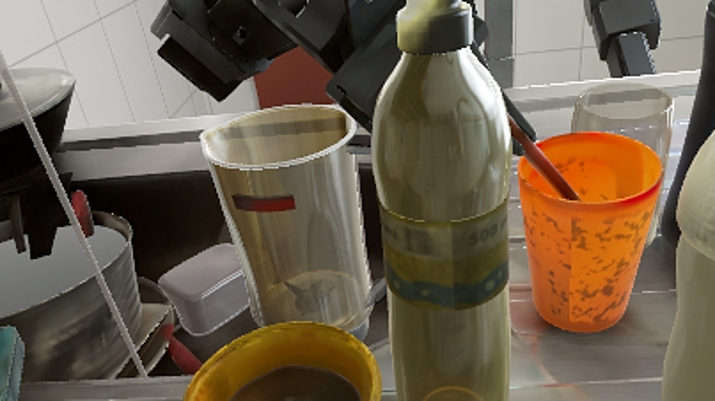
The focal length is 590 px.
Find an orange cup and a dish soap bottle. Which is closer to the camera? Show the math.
Orange cup: pixel (597, 279), depth ≈ 36.0 cm
Dish soap bottle: pixel (442, 133), depth ≈ 21.9 cm
Comparison: 21.9 < 36.0
Answer: dish soap bottle
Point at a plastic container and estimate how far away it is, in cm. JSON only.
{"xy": [201, 286], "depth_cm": 65.9}
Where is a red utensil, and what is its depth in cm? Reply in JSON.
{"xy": [538, 162], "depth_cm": 32.8}
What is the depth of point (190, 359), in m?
0.63
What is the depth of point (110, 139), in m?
0.80
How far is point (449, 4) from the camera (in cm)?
21.2
